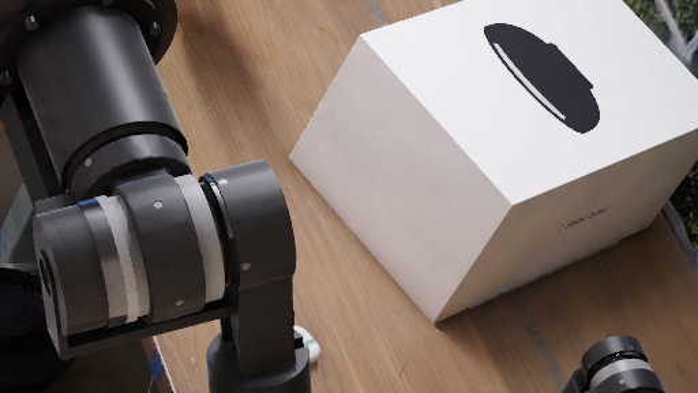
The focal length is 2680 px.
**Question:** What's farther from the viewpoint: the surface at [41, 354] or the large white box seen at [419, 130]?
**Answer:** Looks like the surface at [41, 354].

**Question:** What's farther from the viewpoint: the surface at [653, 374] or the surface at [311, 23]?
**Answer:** Looks like the surface at [311, 23].

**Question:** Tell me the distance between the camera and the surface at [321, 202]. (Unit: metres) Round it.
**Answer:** Roughly 3.0 m from the viewpoint.

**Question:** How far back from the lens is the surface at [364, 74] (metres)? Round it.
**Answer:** 2.9 m.

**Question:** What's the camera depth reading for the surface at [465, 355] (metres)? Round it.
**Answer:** Looks like 2.9 m.

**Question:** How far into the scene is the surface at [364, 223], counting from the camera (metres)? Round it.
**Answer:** I'd estimate 2.9 m.

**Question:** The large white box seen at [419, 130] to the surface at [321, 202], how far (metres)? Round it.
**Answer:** approx 0.2 m

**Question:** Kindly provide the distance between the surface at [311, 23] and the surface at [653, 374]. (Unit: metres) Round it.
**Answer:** It comes to 1.0 m.

